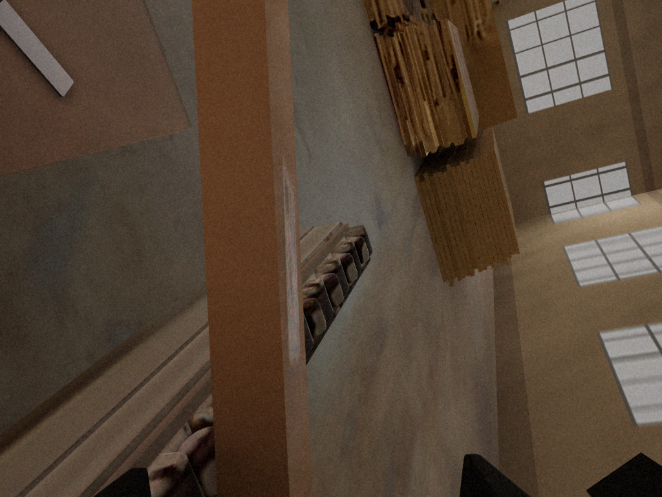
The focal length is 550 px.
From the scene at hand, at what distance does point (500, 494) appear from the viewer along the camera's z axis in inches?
3.44

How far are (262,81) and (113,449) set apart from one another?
6.50 inches

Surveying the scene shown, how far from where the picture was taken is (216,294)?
136 millimetres

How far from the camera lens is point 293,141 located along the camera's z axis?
211 mm

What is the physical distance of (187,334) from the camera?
1.078 ft

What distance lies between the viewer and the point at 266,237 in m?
0.136

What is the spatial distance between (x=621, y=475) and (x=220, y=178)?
0.171 metres

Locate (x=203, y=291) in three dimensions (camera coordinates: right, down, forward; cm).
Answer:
(-9.8, 3.3, 42.3)

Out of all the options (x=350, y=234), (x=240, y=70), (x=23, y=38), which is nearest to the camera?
(x=240, y=70)

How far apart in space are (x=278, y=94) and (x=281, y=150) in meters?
0.017

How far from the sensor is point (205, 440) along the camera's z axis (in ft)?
0.775

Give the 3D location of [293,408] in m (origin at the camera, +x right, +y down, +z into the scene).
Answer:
(-0.011, 0.046, 0.157)

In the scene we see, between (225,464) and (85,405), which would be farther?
(85,405)

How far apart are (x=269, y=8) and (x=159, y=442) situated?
0.176m

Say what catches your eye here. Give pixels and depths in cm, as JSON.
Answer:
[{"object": "small grey bar", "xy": [48, 65], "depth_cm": 41.2}, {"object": "long tan panel", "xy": [249, 320], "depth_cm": 13.6}]

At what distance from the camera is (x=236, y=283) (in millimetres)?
136

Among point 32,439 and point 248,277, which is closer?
point 248,277

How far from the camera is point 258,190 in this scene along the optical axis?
0.446 ft
